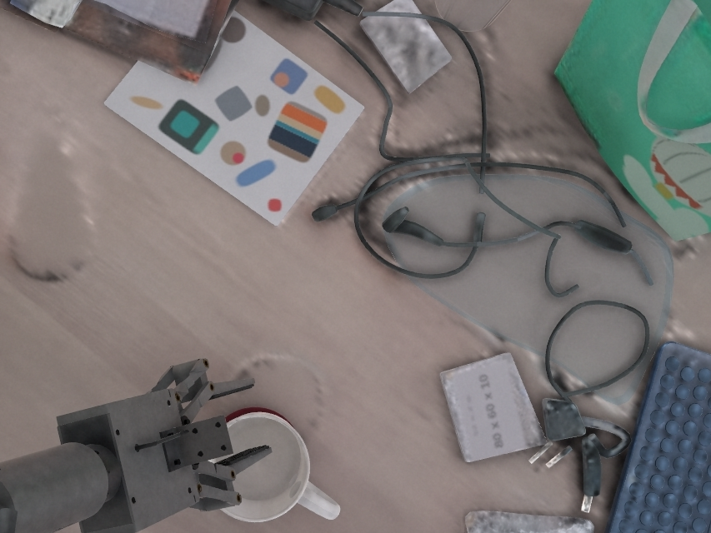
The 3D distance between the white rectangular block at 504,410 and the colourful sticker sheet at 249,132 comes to 14.1 inches.
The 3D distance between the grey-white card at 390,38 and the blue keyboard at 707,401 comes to 18.4 inches.
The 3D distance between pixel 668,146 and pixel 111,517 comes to 22.3 inches.
